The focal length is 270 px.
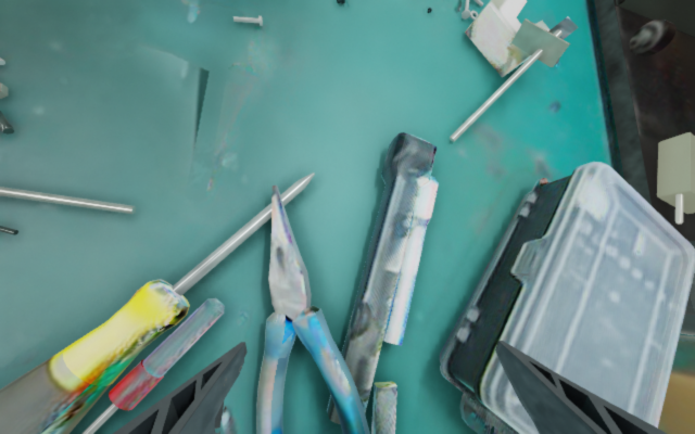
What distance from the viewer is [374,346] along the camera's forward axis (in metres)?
0.141

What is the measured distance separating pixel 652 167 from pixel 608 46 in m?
0.130

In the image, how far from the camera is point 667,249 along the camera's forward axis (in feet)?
0.528

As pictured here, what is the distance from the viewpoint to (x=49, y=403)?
0.096 meters

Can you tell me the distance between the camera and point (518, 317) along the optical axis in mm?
130

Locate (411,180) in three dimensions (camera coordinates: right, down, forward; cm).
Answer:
(3.8, -2.2, 16.1)

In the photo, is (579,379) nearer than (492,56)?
Yes

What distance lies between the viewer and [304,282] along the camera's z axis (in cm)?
13.3

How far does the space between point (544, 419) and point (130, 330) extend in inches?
5.72

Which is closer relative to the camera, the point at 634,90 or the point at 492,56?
the point at 492,56

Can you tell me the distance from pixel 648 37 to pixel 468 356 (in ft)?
1.080

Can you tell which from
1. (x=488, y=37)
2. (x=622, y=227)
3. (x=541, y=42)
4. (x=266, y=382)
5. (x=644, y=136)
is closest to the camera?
(x=266, y=382)

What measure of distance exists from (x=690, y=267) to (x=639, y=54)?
0.699 feet

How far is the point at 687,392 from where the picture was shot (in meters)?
0.185

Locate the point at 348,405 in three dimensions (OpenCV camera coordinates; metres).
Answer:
(0.000, 0.085, 0.121)

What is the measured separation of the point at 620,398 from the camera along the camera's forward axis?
13.2 cm

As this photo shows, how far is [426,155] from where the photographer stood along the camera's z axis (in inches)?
6.47
